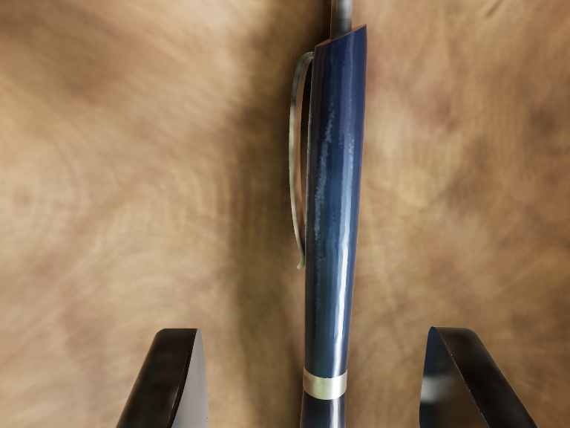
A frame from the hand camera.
Which is nearer in depth, the surface at (263,301) or the pen seen at (340,216)?
A) the pen seen at (340,216)
B) the surface at (263,301)
=> A)
Guess how far the surface at (525,413) is from the lens.
A) 137 mm
B) 65 mm
=> B)
In the actual world, the pen seen at (340,216) is how far from the surface at (116,388)?
A) 123 mm
B) 74 mm
=> B)
How far from the surface at (525,413) is the surface at (202,397)?
A) 74 mm
B) 30 mm
C) 19 mm
D) 47 mm
=> D)
How far is the surface at (116,388) from where the picture was taken?
A) 63 mm
B) 93 mm
C) 202 mm
D) 137 mm
=> D)
closer one? the surface at (178,422) / the surface at (484,150)
A) the surface at (178,422)
B) the surface at (484,150)
=> A)
